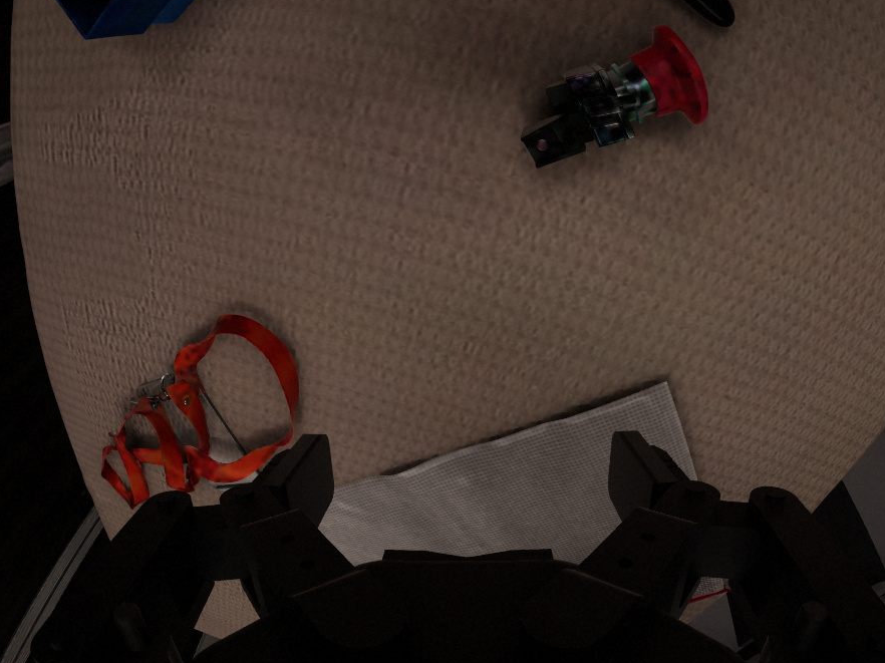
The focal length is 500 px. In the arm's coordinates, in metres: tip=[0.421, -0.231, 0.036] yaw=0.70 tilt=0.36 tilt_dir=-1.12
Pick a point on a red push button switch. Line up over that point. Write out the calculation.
Red push button switch: at (672, 68)
Going straight down, the gripper lands at: (491, 300)
Error right in the image ≈ 0.066 m
Error up in the image ≈ 0.113 m
Image right, in the arm's axes = (cos(yaw), sin(yaw)) = (cos(0.70), sin(0.70)) = (0.765, 0.644)
Image up, in the arm's axes = (-sin(yaw), cos(yaw)) = (-0.644, 0.765)
Move = error right × image right + error up × image up = 0.066 × (0.765, 0.644) + 0.113 × (-0.644, 0.765) = (-0.022, 0.129) m
Goal = tip + move = (0.421, -0.231) + (-0.022, 0.129) = (0.399, -0.102) m
Distance to move = √((-0.022)² + 0.129²) = 0.131 m
Lined up before the move (within 0.02 m)? 0.131 ≥ 0.02, so no
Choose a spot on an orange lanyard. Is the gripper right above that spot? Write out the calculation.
Orange lanyard: at (165, 396)
Going straight down, the gripper lands at: (491, 300)
Error right in the image ≈ -0.210 m
Error up in the image ≈ -0.065 m
Image right, in the arm's axes = (cos(yaw), sin(yaw)) = (cos(0.70), sin(0.70)) = (0.765, 0.644)
Image up, in the arm's axes = (-sin(yaw), cos(yaw)) = (-0.644, 0.765)
Move = error right × image right + error up × image up = -0.210 × (0.765, 0.644) + (-0.065) × (-0.644, 0.765) = (-0.119, -0.185) m
Goal = tip + move = (0.421, -0.231) + (-0.119, -0.185) = (0.302, -0.416) m
Distance to move = √((-0.119)² + (-0.185)²) = 0.220 m
Lined up (within 0.02 m)? 0.220 ≥ 0.02, so no
